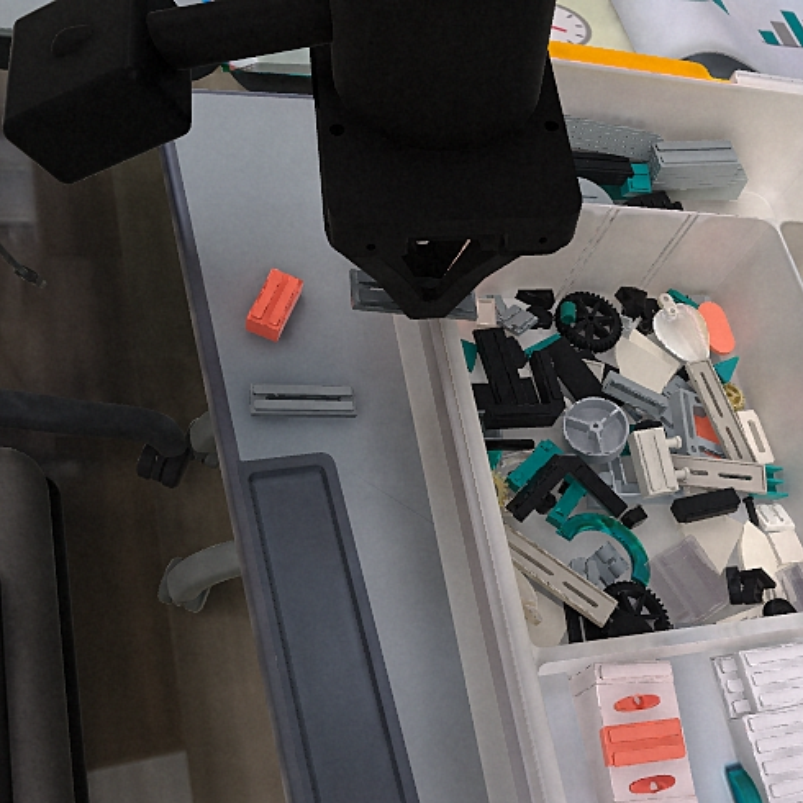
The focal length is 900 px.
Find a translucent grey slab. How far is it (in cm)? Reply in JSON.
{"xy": [703, 590], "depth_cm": 41.7}
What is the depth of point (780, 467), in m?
0.466
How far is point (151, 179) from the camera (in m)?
1.213
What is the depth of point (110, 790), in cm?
86.8
